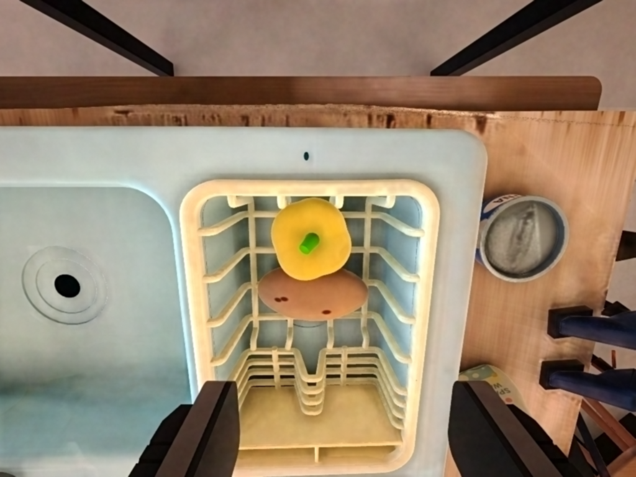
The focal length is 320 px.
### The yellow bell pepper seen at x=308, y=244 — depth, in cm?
Around 15.8 centimeters.

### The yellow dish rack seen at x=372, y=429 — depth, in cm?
Around 20.8 centimeters.

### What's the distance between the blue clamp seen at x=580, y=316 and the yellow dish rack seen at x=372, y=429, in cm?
Around 19.8 centimeters.

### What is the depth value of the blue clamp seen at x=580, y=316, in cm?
Around 26.5 centimeters.

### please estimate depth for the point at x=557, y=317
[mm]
Around 271 millimeters.

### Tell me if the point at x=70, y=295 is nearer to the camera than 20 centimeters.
No.

